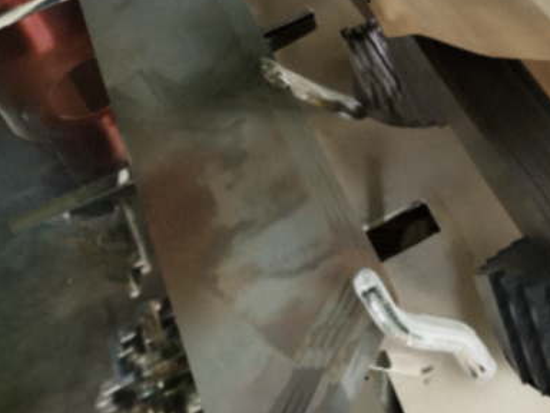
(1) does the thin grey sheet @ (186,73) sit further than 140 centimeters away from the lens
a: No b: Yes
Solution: a
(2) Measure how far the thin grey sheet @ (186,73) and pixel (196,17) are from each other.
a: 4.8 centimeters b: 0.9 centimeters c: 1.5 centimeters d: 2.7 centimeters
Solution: a
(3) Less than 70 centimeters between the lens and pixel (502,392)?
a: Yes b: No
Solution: a
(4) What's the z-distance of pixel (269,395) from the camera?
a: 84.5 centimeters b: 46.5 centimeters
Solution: b
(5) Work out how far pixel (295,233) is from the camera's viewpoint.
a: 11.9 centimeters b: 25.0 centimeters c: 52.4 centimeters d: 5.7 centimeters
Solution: c
